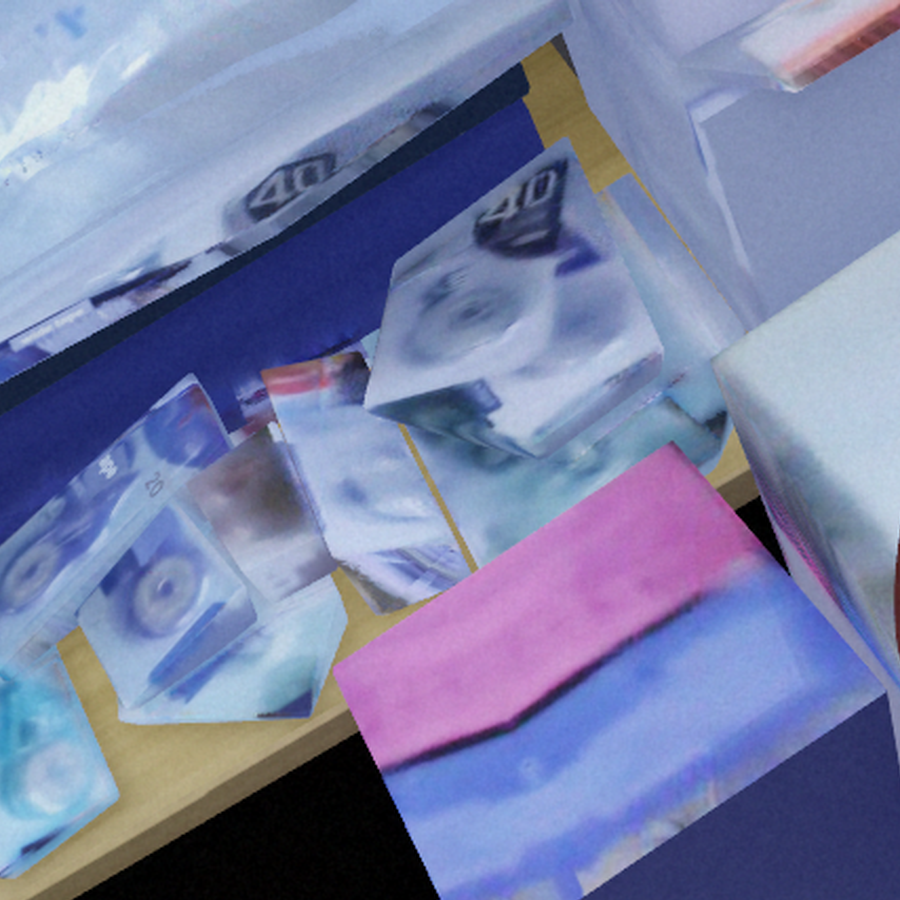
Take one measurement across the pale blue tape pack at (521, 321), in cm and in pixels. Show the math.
Real span ≈ 14.5 cm
Edges: (390, 420), (619, 249)
Span in the image = √((619 - 390)² + (420 - 249)²) = 286 px
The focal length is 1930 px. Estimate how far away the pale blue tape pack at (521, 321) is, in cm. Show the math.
Distance from the camera = focal length × real span / span in the image = 1930 × 14.5 / 286 = 97.8 cm
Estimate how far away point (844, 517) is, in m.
0.774
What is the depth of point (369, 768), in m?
0.996
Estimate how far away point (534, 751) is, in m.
0.816
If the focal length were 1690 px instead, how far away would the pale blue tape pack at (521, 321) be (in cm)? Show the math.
Distance from the camera = focal length × real span / span in the image = 1690 × 14.5 / 286 = 85.7 cm
